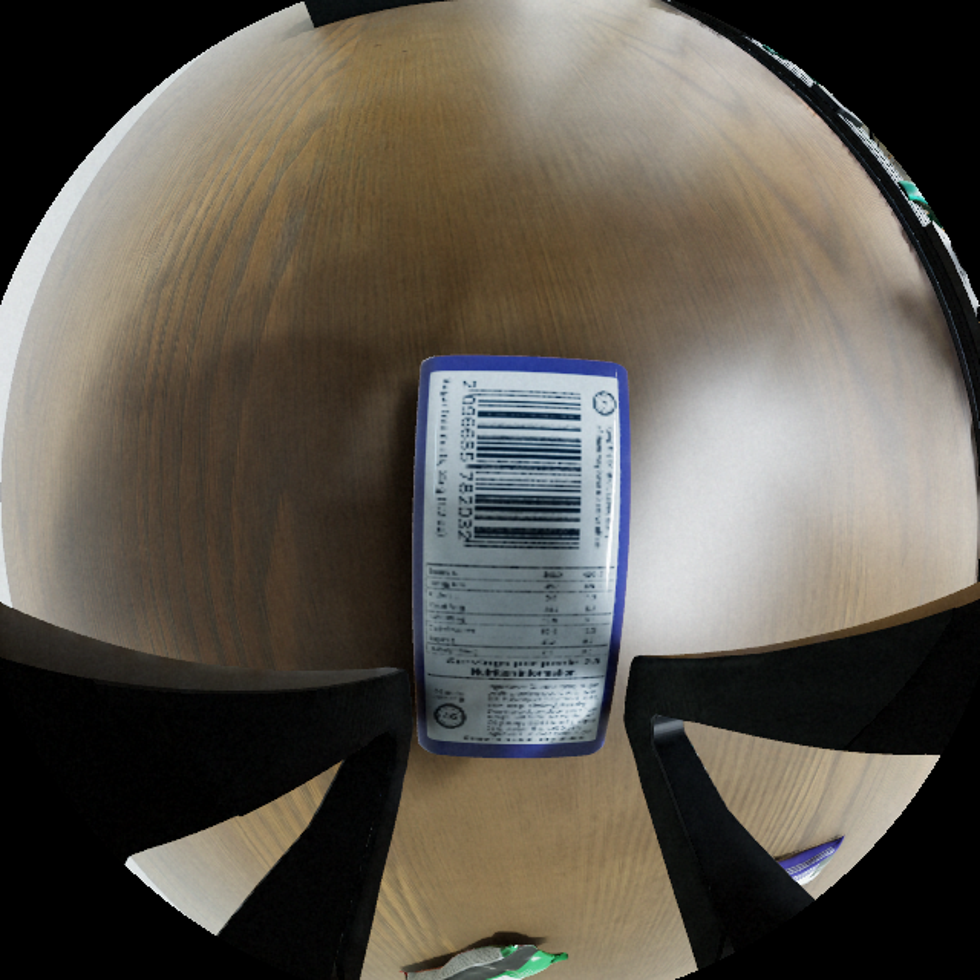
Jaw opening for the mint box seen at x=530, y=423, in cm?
3.7
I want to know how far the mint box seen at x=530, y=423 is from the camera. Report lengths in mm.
59
